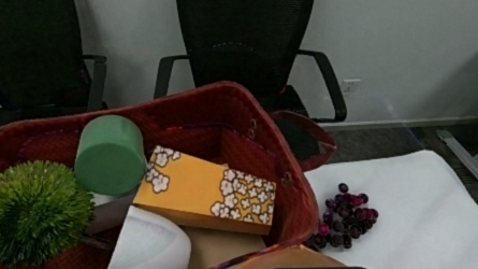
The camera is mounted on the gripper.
Question: Depth reading at the green spiky potted plant?
Answer: 24.7 cm

Question: In the real world, how long is the green cup?
Answer: 10.7 cm

Question: Which one's nearer, the dark red grapes or the green cup?
Answer: the green cup

Question: Say how far the green spiky potted plant @ x=6, y=209 is from the green cup @ x=113, y=159.
Answer: 10.8 cm

